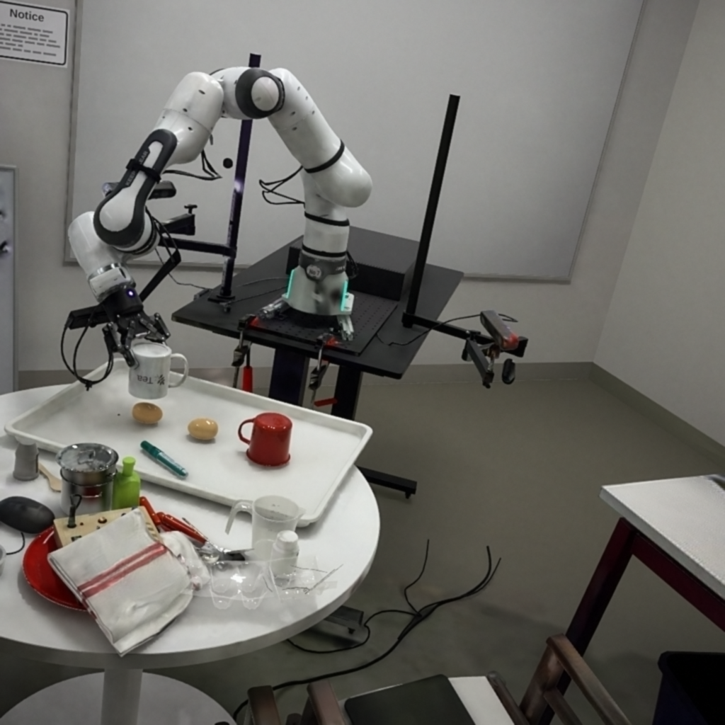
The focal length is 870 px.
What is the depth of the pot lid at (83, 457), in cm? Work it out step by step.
Actual span ≈ 9.9 cm
Edge pixels: (56, 457), (115, 457)
Span in pixels = 115 - 56 = 59 px
Depth = focal length · actual span / span in pixels = 870 · 9.9 / 59 = 146.0 cm
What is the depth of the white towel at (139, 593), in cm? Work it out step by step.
Actual span ≈ 18.5 cm
Edge pixels: (92, 532), (166, 628)
Span in pixels = √((166 - 92)² + (628 - 532)²) = 121 px
Depth = focal length · actual span / span in pixels = 870 · 18.5 / 121 = 133.0 cm
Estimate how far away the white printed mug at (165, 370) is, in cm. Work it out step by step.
Actual span ≈ 12.1 cm
Edge pixels: (128, 369), (188, 372)
Span in pixels = √((188 - 128)² + (372 - 369)²) = 60 px
Depth = focal length · actual span / span in pixels = 870 · 12.1 / 60 = 175.4 cm
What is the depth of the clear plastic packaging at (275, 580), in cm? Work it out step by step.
Actual span ≈ 21.6 cm
Edge pixels: (188, 584), (326, 578)
Span in pixels = √((326 - 188)² + (584 - 578)²) = 138 px
Depth = focal length · actual span / span in pixels = 870 · 21.6 / 138 = 136.2 cm
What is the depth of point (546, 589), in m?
2.84
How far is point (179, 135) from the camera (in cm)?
178.4
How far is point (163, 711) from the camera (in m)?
2.07
